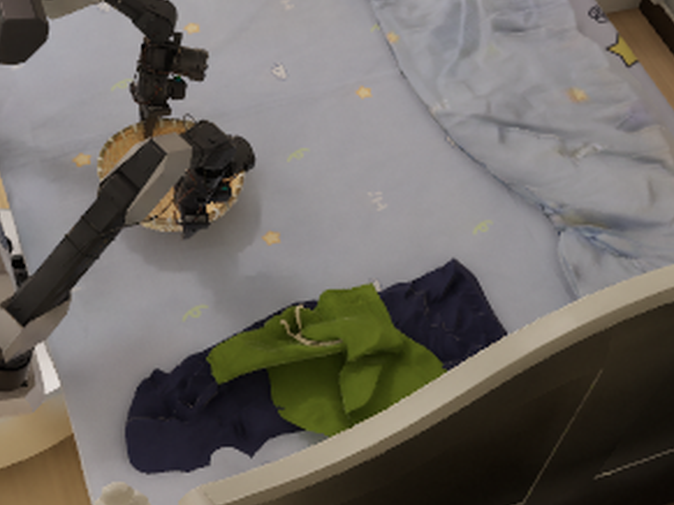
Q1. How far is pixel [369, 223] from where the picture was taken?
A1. roughly 2.16m

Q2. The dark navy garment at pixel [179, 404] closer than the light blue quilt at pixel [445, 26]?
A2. yes

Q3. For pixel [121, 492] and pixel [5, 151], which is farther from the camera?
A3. pixel [5, 151]

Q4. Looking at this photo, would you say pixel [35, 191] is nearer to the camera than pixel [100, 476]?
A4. no

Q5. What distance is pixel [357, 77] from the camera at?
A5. roughly 2.41m

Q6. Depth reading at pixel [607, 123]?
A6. roughly 2.34m

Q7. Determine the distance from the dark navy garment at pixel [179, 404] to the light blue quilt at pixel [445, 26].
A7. roughly 1.15m

